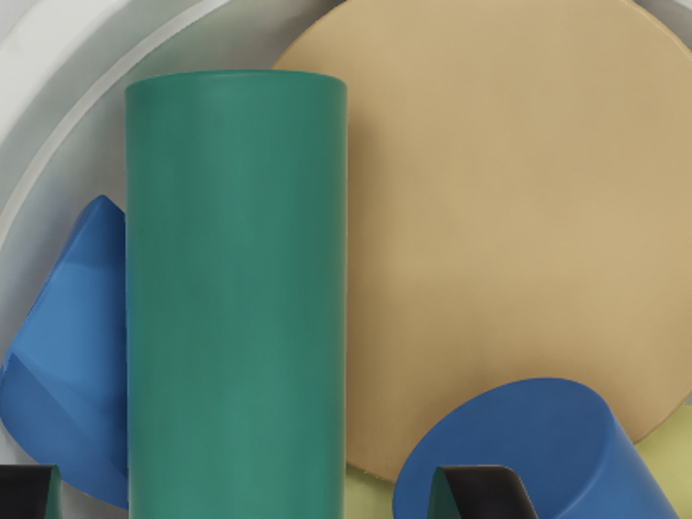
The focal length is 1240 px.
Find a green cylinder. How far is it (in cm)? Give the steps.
Position in the image: (206, 192)
Endpoints: (127, 312), (345, 312)
Size in pixels = 345 − 127 = 218 px
Real size ≈ 2.8 cm
Distance = focal length × real size / size in pixels = 1240 × 2.8 / 218 = 15.9 cm
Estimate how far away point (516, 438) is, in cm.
15.3
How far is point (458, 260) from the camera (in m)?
0.17
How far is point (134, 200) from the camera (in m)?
0.16
